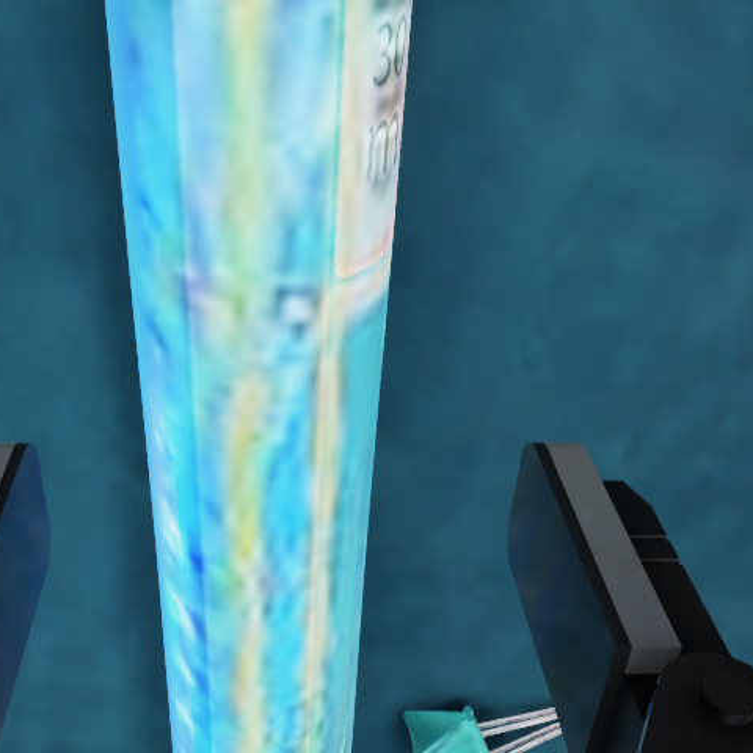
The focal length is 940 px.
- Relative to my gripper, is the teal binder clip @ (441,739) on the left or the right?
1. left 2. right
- 2.
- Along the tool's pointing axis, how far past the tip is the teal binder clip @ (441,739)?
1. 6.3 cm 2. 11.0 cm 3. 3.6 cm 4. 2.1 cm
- 1.
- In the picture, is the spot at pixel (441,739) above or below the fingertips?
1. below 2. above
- 1.
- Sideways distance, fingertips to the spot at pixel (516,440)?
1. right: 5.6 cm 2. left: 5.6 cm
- 1.
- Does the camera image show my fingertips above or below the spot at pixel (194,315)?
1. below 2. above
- 1.
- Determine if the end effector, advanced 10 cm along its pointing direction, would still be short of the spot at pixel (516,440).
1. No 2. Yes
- 1.
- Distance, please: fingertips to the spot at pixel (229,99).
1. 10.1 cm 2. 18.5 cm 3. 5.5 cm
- 3.
